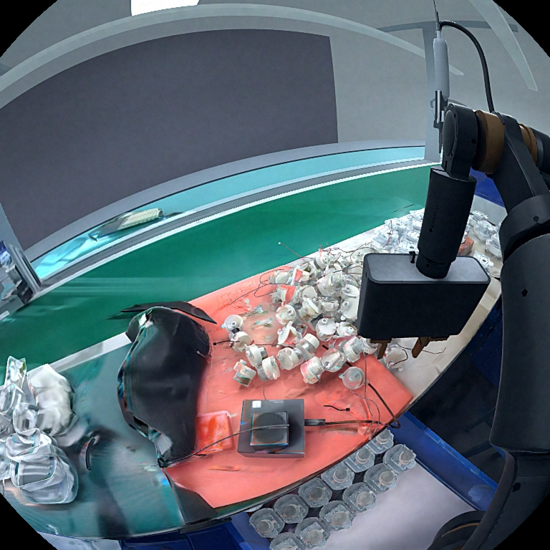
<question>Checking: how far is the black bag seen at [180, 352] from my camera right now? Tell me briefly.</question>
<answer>Estimated at 322 mm.</answer>
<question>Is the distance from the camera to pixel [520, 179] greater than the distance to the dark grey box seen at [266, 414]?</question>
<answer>nope</answer>
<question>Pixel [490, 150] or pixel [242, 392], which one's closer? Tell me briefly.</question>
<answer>Pixel [490, 150].</answer>
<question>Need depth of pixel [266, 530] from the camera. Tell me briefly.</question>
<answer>It's roughly 267 mm from the lens.</answer>
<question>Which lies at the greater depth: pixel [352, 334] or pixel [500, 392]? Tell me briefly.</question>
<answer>Pixel [352, 334] is further.</answer>
